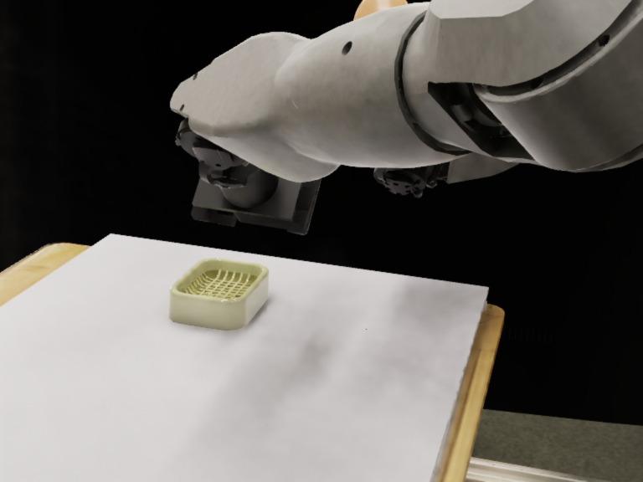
Does the gap between the lens and point (316, 338) exceed 2600 mm? Answer: no
Find the distance between the pale green soap dish at pixel (216, 286) and the camera. Answer: 1181 mm
Work out how far the pale green soap dish at pixel (216, 286) is from point (367, 93). Answer: 567 mm
What is the true 3D distance from point (507, 87) to point (189, 326)? Answer: 639 mm
how far away is point (501, 154) from the camera in this shot Answer: 621 mm
am i right that point (367, 93) is further from camera than point (507, 87) Answer: yes
what's the gap in depth from point (364, 415) to point (189, 326) Answer: 163 mm
